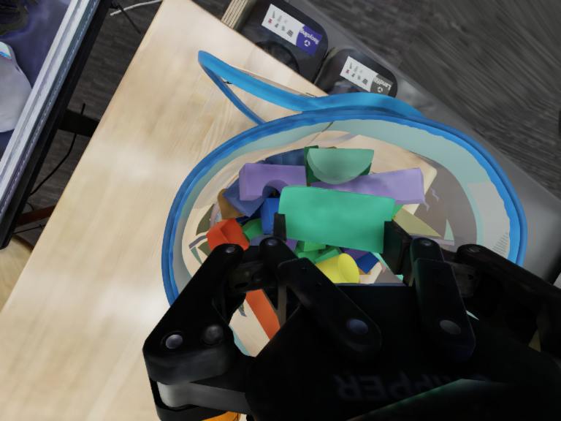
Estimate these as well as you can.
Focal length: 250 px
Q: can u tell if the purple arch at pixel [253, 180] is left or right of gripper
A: Left
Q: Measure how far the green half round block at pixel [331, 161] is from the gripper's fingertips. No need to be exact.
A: 14 centimetres
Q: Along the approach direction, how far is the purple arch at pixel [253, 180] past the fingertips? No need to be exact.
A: 12 centimetres
